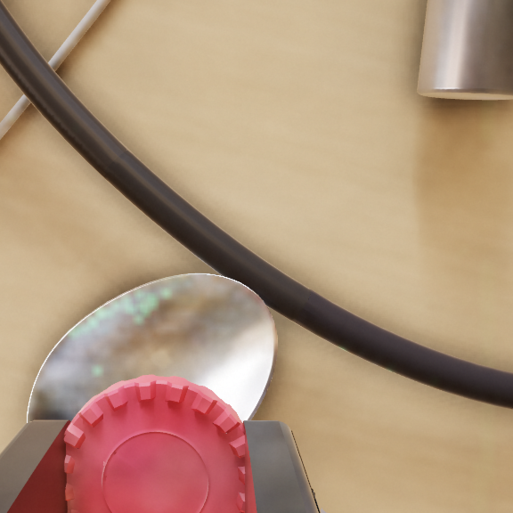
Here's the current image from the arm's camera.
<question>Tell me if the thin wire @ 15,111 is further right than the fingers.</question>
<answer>no</answer>
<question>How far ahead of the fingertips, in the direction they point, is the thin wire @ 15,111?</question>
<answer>0.039 m</answer>
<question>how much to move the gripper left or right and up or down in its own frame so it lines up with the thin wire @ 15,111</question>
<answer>0.034 m to the left / 0.065 m up</answer>
